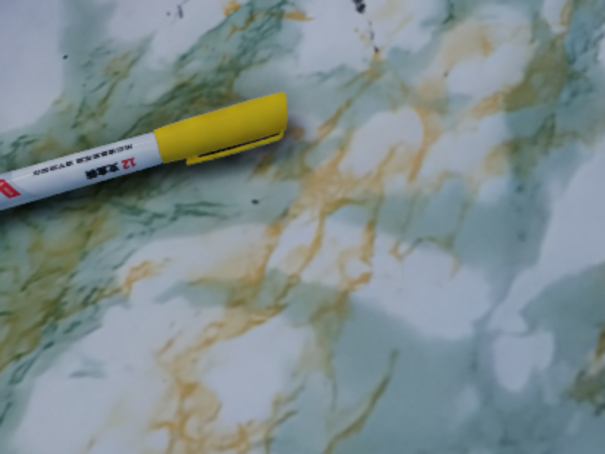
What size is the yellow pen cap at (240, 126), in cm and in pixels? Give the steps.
True size ≈ 4.0 cm
Endpoints: (160, 151), (287, 113)
Apparent size = sqrt((287 - 160)^2 + (151 - 113)^2) = 133 px
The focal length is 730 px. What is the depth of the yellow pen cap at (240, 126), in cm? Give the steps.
Distance = focal length * true size / apparent size = 730 * 4.0 / 133 = 22.0 cm
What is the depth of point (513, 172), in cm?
22.9
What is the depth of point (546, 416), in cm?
20.5
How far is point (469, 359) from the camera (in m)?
0.210
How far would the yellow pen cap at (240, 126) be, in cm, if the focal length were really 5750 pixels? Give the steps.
Distance = focal length * true size / apparent size = 5750 * 4.0 / 133 = 172.9 cm
